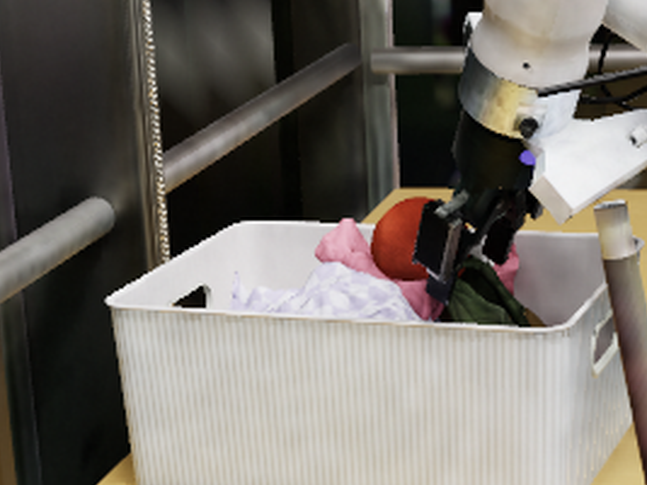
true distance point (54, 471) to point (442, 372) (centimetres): 59
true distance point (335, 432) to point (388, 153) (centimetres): 127
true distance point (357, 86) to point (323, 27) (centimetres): 9
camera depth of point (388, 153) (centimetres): 275
